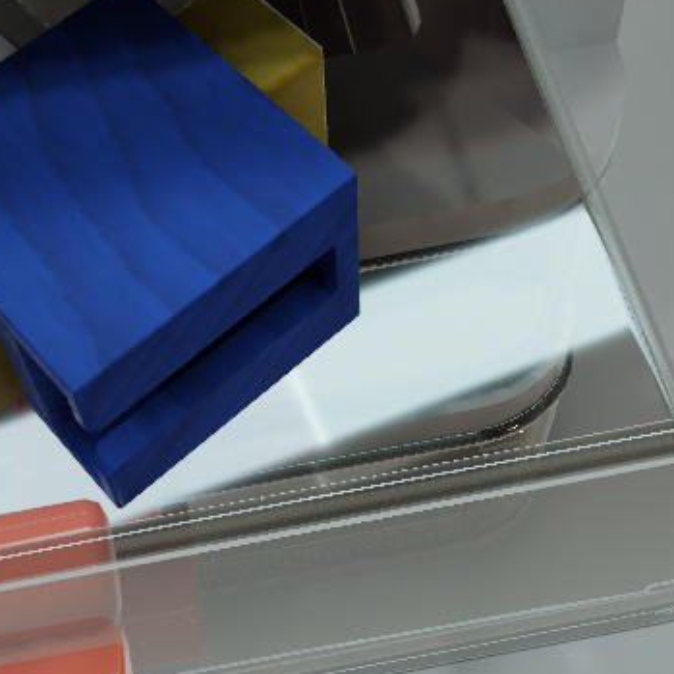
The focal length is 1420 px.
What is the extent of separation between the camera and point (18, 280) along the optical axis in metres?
0.11

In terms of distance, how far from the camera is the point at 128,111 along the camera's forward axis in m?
0.12

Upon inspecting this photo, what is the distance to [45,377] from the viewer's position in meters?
0.12

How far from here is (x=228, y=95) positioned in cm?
12.2

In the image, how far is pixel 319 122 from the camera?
5.36 inches
